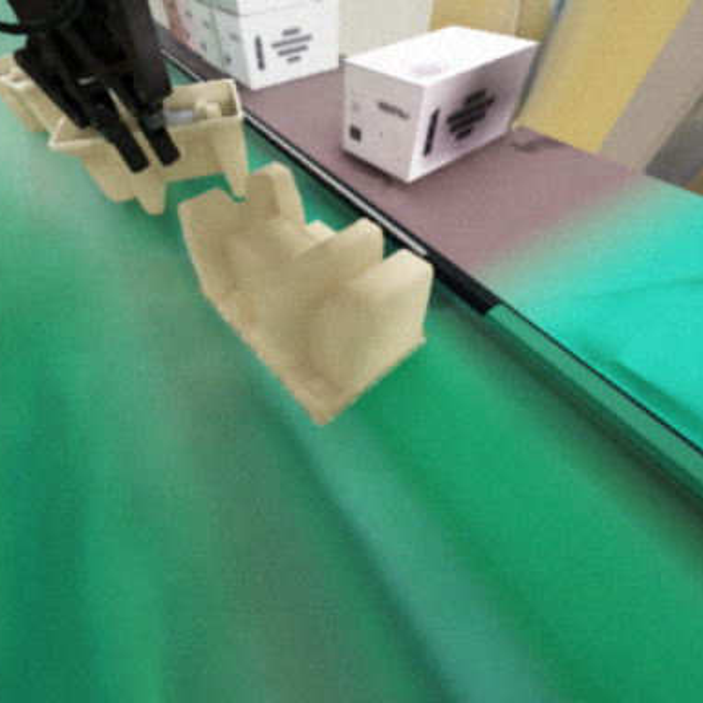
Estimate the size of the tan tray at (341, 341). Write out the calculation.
Actual size ≈ 21.6 cm
Edges: (245, 199), (393, 368)
Size in pixels = √((393 - 245)² + (368 - 199)²) = 225 px
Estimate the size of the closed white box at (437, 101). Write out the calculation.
Actual size ≈ 26.8 cm
Edges: (342, 131), (527, 74)
Size in pixels = √((527 - 342)² + (131 - 74)²) = 194 px
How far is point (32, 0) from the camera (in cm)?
22.1
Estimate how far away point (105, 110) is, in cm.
28.1
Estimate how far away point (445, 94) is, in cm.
37.8
